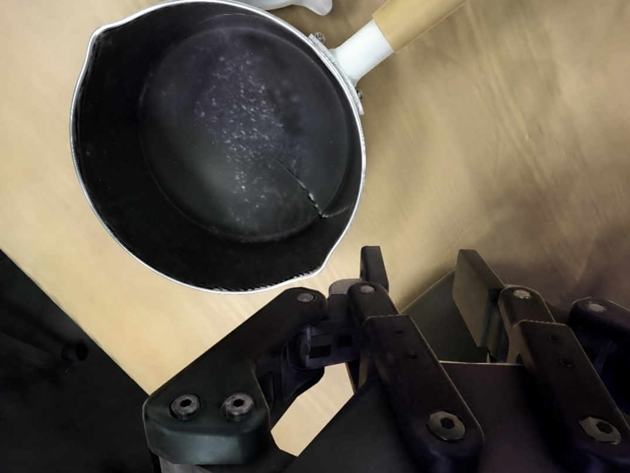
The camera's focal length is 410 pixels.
The saucepan at x=203, y=141 lies at a distance from the spot at pixel x=142, y=170 of about 4.9 cm.
When the saucepan at x=203, y=141 and the spot at pixel x=69, y=353 are compared by distance to the camera, the closer is the saucepan at x=203, y=141.
From where the picture was taken, the spot at pixel x=203, y=127 is about 30.0 cm away.
